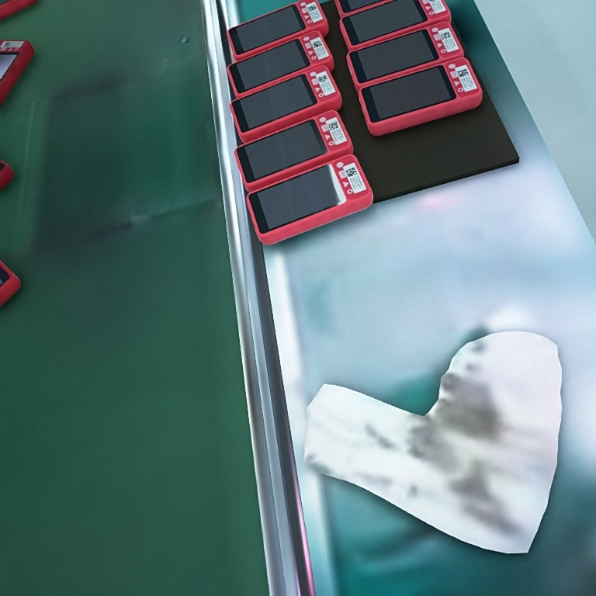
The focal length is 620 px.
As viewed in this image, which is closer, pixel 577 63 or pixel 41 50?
pixel 41 50

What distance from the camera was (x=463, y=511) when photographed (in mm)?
457

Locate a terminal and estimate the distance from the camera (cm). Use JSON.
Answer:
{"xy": [287, 211], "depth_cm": 61.5}

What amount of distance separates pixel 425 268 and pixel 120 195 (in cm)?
36.9

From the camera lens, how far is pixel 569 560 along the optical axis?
1.437 ft

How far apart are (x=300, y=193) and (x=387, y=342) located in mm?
178

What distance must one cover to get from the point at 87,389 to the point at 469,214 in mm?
408

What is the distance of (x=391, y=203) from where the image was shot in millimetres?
627

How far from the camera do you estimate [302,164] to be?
0.642 meters

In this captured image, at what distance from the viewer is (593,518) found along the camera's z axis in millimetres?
447

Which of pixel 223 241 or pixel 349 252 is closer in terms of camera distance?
pixel 349 252

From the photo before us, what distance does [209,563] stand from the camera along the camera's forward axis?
19.55 inches

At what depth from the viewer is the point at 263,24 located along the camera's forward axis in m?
0.772

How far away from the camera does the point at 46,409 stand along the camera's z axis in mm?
604

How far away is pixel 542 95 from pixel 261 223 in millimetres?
1296

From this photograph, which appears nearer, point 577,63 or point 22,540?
point 22,540

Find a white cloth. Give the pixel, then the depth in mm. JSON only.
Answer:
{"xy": [511, 403], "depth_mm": 489}

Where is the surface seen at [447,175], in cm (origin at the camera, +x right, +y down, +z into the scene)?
(14.9, -12.2, 61.7)

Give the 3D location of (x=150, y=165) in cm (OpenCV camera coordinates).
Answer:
(-17.5, -15.8, 73.9)
